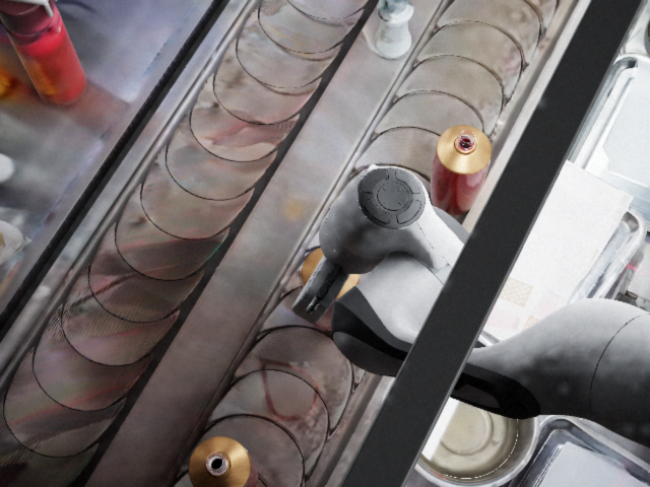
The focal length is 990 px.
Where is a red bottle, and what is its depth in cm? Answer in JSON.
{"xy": [455, 179], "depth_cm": 140.1}
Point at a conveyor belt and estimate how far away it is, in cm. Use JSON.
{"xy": [242, 131], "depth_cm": 160.9}
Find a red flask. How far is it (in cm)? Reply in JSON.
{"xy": [36, 50], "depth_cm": 148.9}
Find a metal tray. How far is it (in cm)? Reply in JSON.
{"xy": [606, 264], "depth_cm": 147.9}
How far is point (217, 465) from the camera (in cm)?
129.1
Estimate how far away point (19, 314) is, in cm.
149.2
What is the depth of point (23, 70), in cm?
168.1
